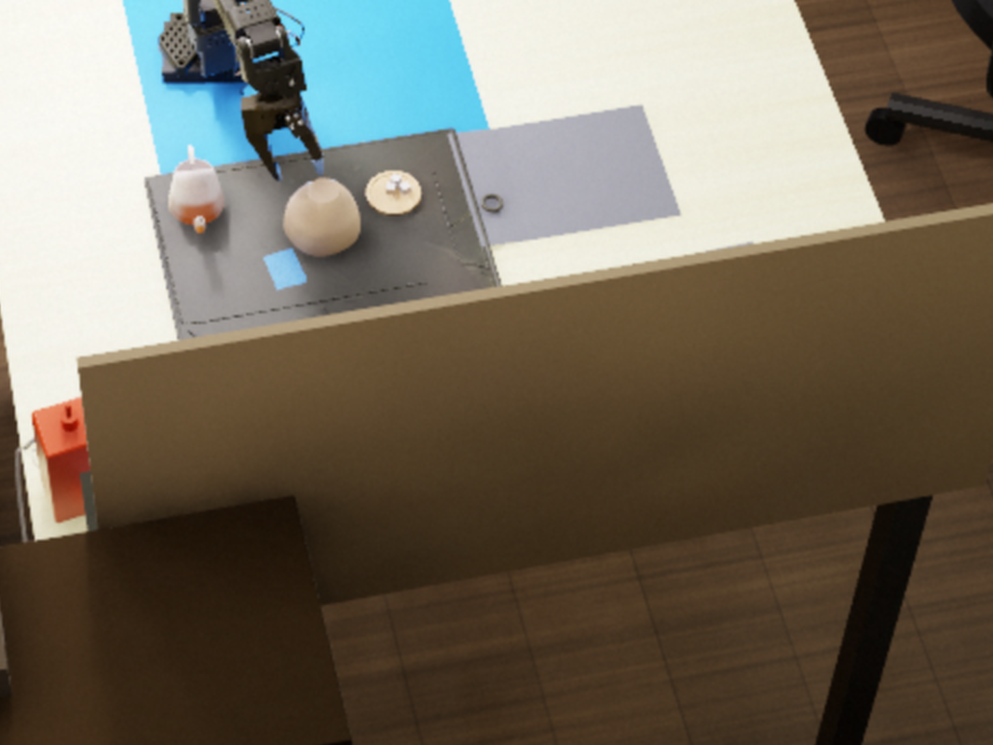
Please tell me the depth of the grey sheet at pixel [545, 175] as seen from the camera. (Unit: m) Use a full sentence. From the look of it, the grey sheet at pixel [545, 175] is 3.31 metres from the camera.
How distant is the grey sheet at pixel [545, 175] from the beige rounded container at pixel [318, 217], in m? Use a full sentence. A straight line from the beige rounded container at pixel [318, 217] to the grey sheet at pixel [545, 175] would be 0.28 metres long.
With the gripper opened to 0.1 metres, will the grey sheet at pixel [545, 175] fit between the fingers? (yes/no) No
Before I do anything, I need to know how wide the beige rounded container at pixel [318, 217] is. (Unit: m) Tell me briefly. The beige rounded container at pixel [318, 217] measures 0.08 metres across.
